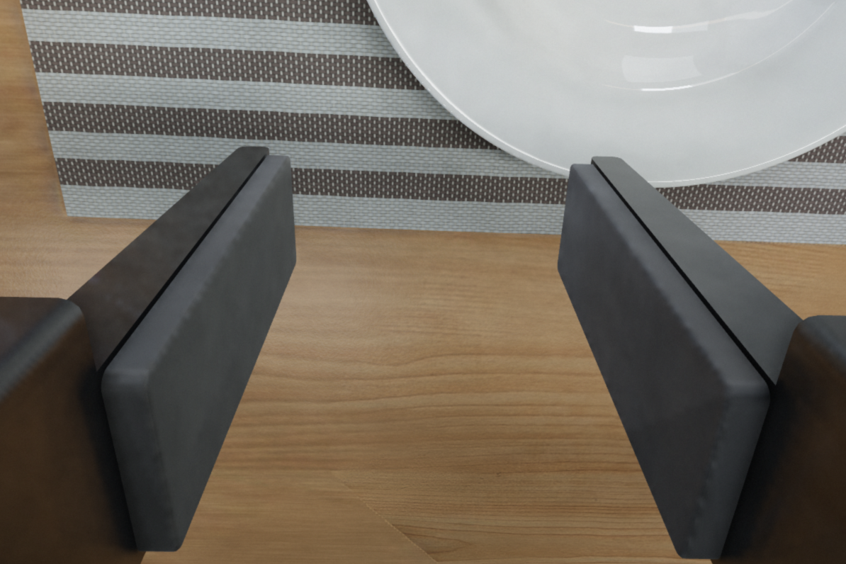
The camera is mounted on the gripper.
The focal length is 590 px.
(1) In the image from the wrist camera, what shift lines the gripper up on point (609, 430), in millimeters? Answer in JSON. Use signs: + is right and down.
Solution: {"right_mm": 93, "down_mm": 188}
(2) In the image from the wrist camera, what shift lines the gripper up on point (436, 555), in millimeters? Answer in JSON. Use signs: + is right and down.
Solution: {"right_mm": 5, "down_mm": 279}
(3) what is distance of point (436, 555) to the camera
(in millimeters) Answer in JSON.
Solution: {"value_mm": 336}
